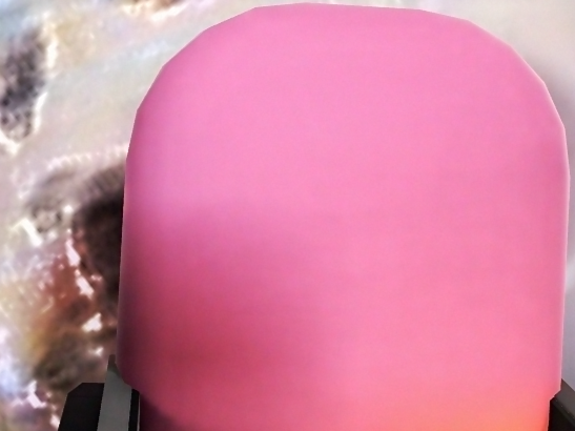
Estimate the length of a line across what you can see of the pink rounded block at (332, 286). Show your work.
Real size ≈ 7.5 cm
Opposite edges: (119, 275), (564, 299)
Size in pixels = √((564 − 119)² + (299 − 275)²) = 446 px
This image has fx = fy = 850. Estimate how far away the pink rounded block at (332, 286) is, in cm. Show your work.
Distance = focal length × real size ÷ size in pixels = 850 × 7.5 ÷ 446 = 14.3 cm
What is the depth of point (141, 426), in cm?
14.3
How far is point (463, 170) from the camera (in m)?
0.140
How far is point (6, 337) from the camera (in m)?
0.193
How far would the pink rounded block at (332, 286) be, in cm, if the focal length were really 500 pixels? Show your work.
Distance = focal length × real size ÷ size in pixels = 500 × 7.5 ÷ 446 = 8.4 cm
